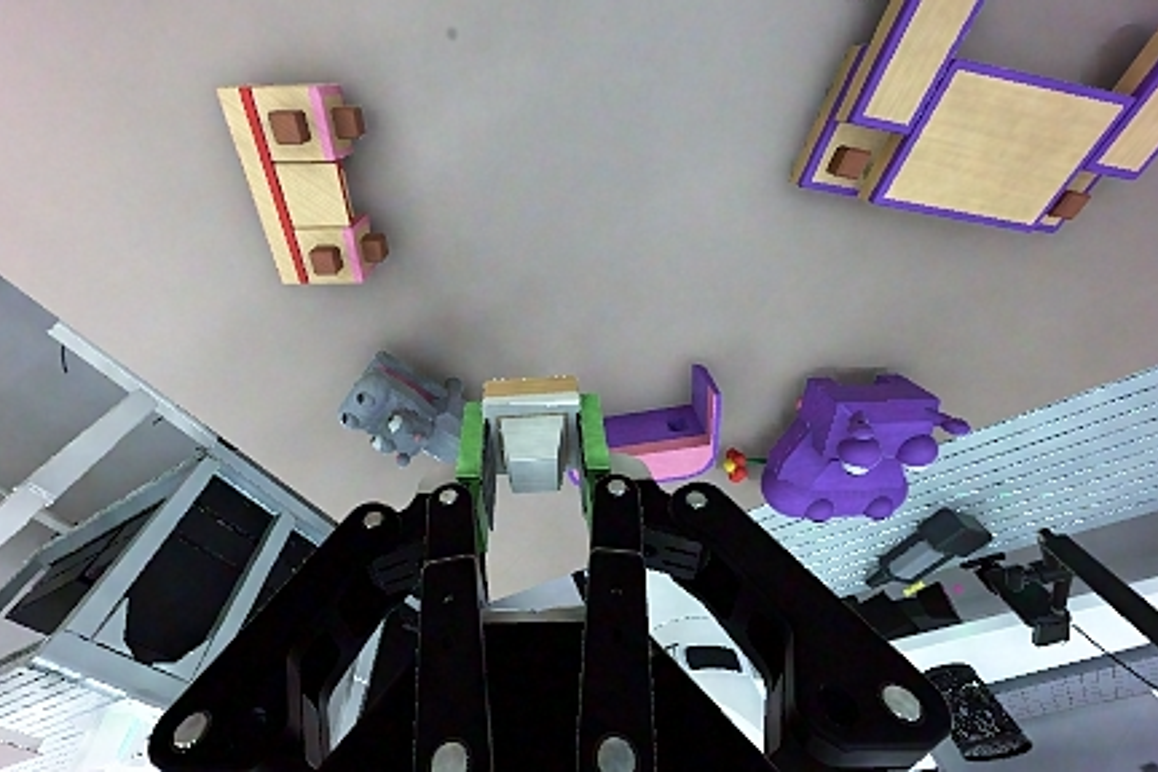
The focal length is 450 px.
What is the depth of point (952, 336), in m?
0.32
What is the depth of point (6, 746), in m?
0.77
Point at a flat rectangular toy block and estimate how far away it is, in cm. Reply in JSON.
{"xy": [971, 170], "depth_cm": 22.9}
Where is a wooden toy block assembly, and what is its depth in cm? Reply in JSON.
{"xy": [325, 135], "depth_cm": 21.9}
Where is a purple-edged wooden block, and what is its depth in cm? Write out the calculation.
Location: (899, 76)
Edge pixels: (871, 41), (943, 77)
Size in the image = √((943 - 871)² + (77 - 41)²) = 80 px
Actual size ≈ 3.6 cm
Depth = focal length · actual size / size in the image = 450 · 3.6 / 80 = 20.2 cm
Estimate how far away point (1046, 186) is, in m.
0.23
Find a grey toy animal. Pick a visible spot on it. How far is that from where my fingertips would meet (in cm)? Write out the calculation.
Where the fingertips would meet: at (534, 422), depth ≈ 16.1 cm
Grey toy animal: at (398, 400), depth ≈ 28.1 cm
Ahead = object depth - fingertip depth = 28.1 - 16.1 = 12.0 cm
Right of the fingertips ≈ -8.4 cm
Down from the fingertips ≈ -0.4 cm
Total distance = √(ahead² + right² + down²) = √(12.0² + (-8.4)² + (-0.4)²) = 14.7 cm
